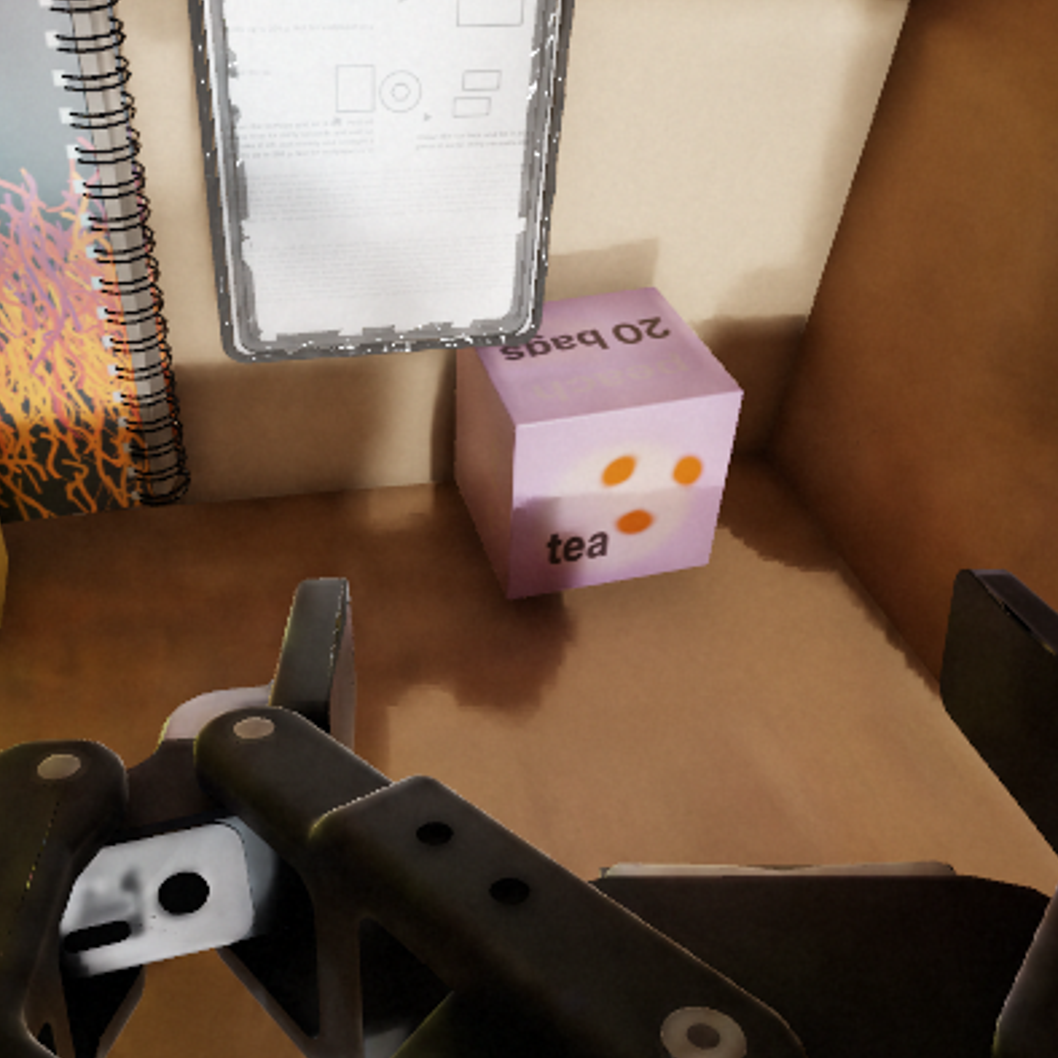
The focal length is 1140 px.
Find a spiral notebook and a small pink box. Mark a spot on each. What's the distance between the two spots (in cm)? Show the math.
Spiral notebook: at (46, 178), depth ≈ 26.7 cm
Small pink box: at (559, 412), depth ≈ 29.1 cm
Offset in the image plane ≈ 13.4 cm
Depth offset = 29.1 - 26.7 = 2.4 cm
Total distance = √(offset in the image plane² + depth offset²) = √(13.4² + 2.4²) = 13.6 cm
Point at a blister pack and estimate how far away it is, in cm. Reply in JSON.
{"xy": [388, 81], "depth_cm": 26.2}
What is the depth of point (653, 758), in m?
0.291
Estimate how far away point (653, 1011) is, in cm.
7.3
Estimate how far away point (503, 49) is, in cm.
26.3
